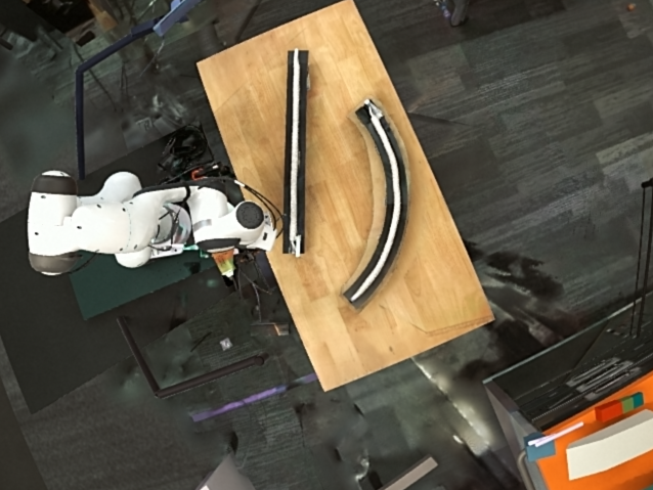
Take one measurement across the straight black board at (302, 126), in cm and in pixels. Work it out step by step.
Real size ≈ 66.5 cm
Edge pixels: (301, 253), (304, 50)
Apparent size = √((304 - 301)² + (253 - 50)²) = 203 px
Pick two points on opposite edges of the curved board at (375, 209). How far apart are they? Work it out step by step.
Real size ≈ 62.3 cm
Edge pixels: (372, 299), (380, 102)
Apparent size = √((380 - 372)² + (299 - 102)²) = 197 px
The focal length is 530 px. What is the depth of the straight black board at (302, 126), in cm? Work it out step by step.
Depth = focal length × real size / apparent size = 530 × 66.5 / 203 = 173.6 cm
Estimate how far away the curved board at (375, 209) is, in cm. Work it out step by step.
Depth = focal length × real size / apparent size = 530 × 62.3 / 197 = 167.6 cm
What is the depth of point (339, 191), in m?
1.693
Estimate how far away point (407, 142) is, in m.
1.707
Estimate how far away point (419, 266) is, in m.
1.662
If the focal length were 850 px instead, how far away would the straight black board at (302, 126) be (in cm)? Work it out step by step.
Depth = focal length × real size / apparent size = 850 × 66.5 / 203 = 278.4 cm
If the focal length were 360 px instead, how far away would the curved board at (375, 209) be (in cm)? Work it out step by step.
Depth = focal length × real size / apparent size = 360 × 62.3 / 197 = 113.8 cm
